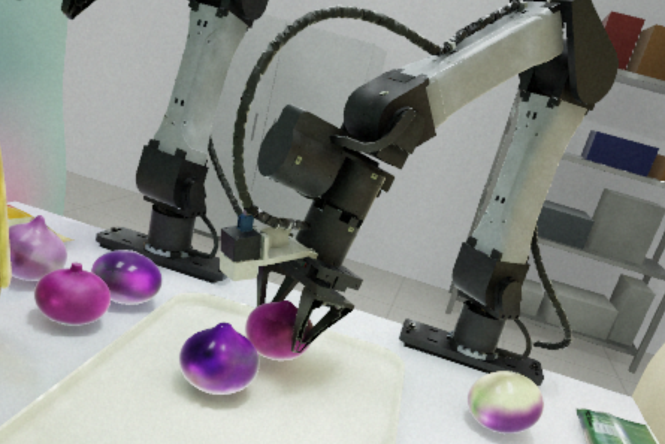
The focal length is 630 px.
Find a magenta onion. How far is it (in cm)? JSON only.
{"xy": [69, 295], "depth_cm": 63.6}
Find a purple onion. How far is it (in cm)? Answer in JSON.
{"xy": [132, 269], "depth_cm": 72.1}
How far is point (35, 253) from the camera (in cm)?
70.6
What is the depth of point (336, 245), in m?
0.640
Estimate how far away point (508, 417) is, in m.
0.659
